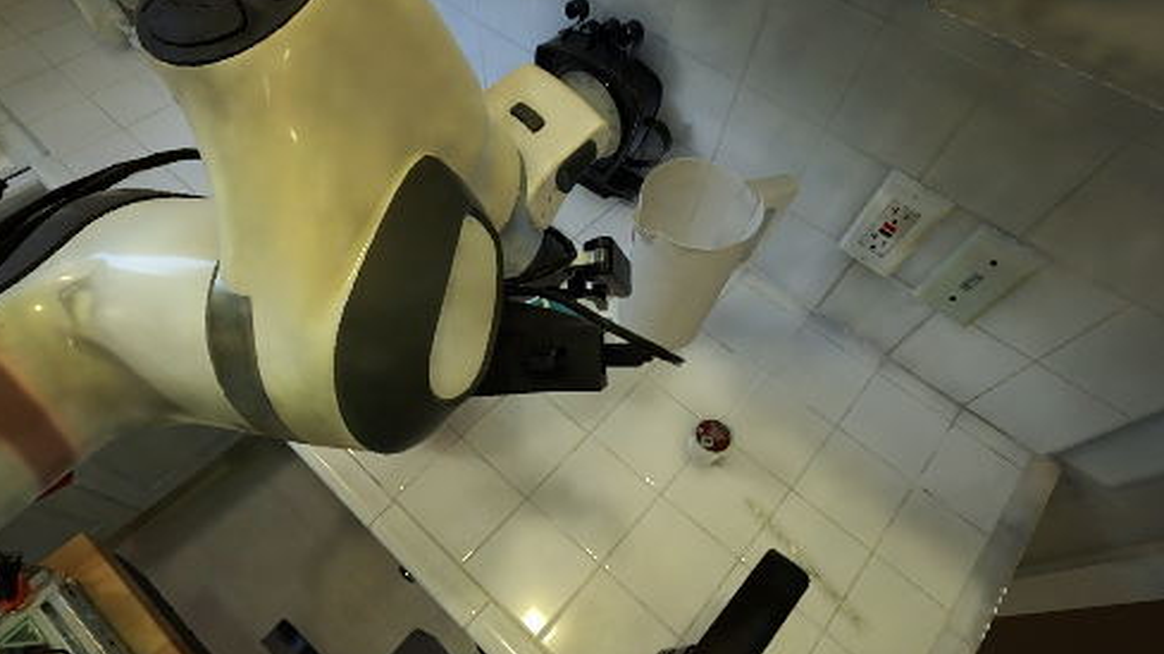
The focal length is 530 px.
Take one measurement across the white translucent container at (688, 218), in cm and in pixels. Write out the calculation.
Actual size: about 12.6 cm
Opposite edges: (637, 206), (736, 269)
Size in pixels = sqrt((736 - 637)^2 + (269 - 206)^2) = 117 px
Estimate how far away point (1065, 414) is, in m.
0.61
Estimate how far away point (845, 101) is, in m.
0.56
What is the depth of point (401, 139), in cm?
17.7
